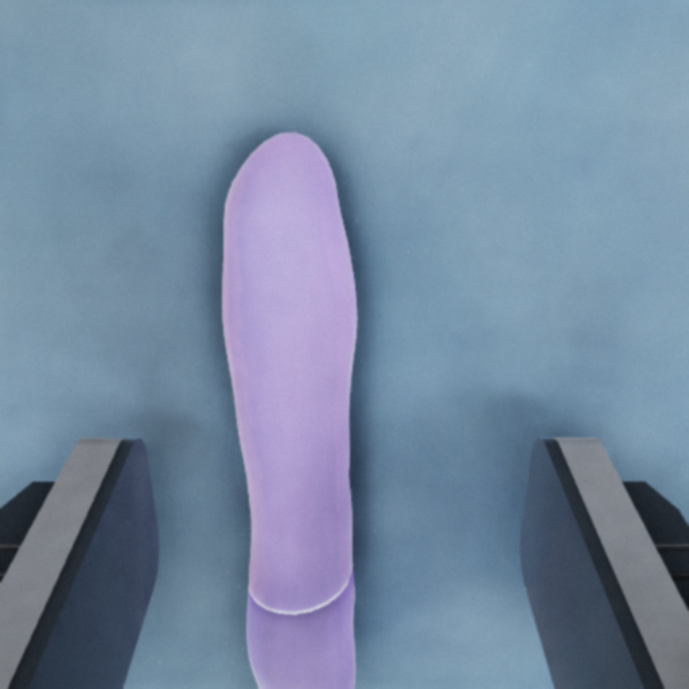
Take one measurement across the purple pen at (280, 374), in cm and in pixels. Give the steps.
True size ~ 1.4 cm
Edge pixels: (230, 374), (351, 374)
Size in pixels = 351 - 230 = 121 px
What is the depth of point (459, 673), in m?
0.133
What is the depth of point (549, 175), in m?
0.092
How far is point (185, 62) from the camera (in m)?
0.085
